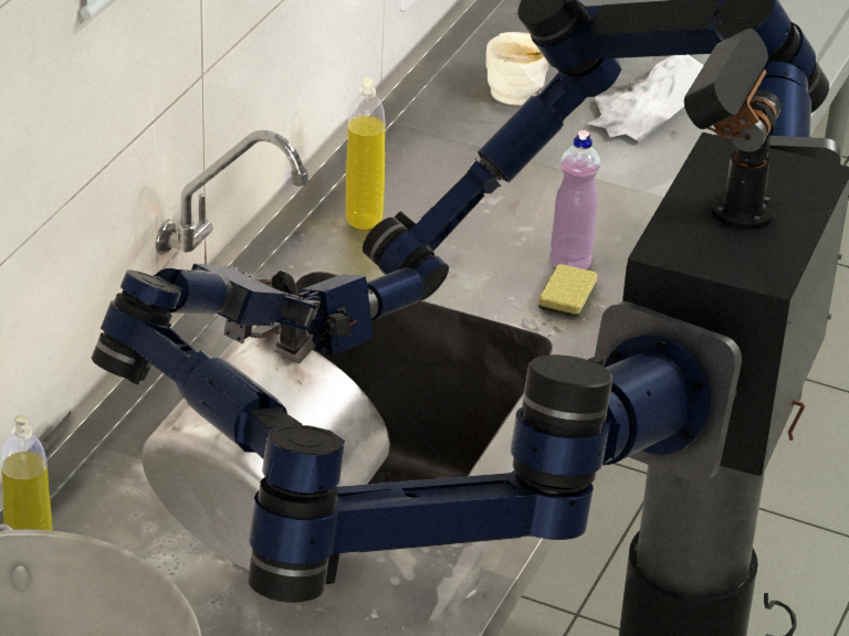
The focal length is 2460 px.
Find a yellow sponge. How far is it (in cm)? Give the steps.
Pixel: (570, 281)
Edge pixels: (545, 284), (590, 296)
Span in pixels = √((590 − 545)² + (296 − 284)²) = 47 px
Physical span ≈ 6.7 cm
Depth = focal length × physical span / span in pixels = 2460 × 6.7 / 47 = 350.7 cm
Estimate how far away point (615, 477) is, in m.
4.665
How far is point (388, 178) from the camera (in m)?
3.818
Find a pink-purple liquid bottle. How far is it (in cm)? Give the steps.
Pixel: (568, 250)
Edge pixels: (555, 205), (596, 209)
Span in pixels = √((596 − 555)² + (209 − 205)²) = 41 px
Physical span ≈ 6.1 cm
Depth = focal length × physical span / span in pixels = 2460 × 6.1 / 41 = 366.0 cm
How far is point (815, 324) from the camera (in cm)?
283.8
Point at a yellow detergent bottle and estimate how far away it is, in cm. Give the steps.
Pixel: (363, 170)
Edge pixels: (346, 161), (384, 162)
Span in pixels = √((384 − 346)² + (162 − 161)²) = 38 px
Physical span ≈ 5.7 cm
Depth = focal length × physical span / span in pixels = 2460 × 5.7 / 38 = 369.0 cm
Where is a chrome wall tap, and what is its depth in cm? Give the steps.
Pixel: (179, 242)
Edge pixels: (156, 236), (200, 236)
Span in pixels = 200 − 156 = 44 px
Physical span ≈ 6.0 cm
Depth = focal length × physical span / span in pixels = 2460 × 6.0 / 44 = 335.5 cm
